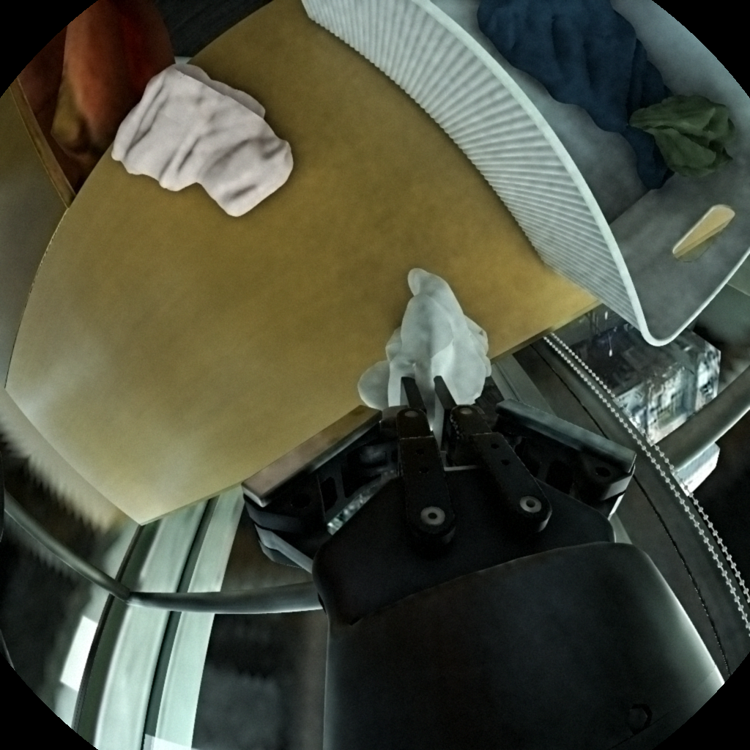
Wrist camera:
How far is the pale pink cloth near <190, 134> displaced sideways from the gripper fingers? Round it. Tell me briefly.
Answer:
18 cm to the left, approximately.
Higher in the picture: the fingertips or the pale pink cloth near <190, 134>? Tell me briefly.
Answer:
In the picture, the pale pink cloth near <190, 134> appears higher than the fingertips.
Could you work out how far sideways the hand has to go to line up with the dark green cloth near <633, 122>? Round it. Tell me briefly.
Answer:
Looks like 20 cm to the right.
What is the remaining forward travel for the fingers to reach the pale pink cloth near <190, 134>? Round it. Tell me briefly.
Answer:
Around 10 cm forward.
